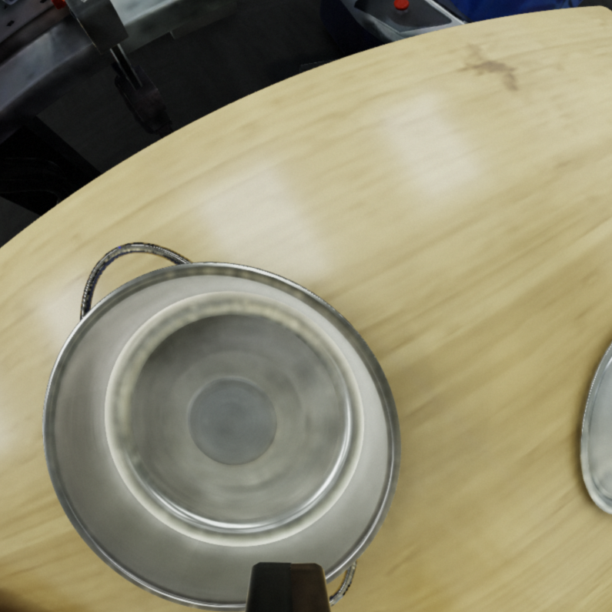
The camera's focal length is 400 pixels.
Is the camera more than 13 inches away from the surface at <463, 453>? No
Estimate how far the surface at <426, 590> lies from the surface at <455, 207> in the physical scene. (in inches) The direct distance between the surface at <455, 207> and the surface at <426, 590> works out to 7.7 inches.
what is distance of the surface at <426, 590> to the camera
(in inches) The surface at <426, 590> sits 6.5 inches from the camera.
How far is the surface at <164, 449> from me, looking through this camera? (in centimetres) From the viewpoint of this photo, the surface at <164, 449> is 16.6 centimetres away.
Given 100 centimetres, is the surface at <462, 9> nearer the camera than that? Yes
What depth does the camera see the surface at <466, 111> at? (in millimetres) The depth of the surface at <466, 111> is 186 millimetres.
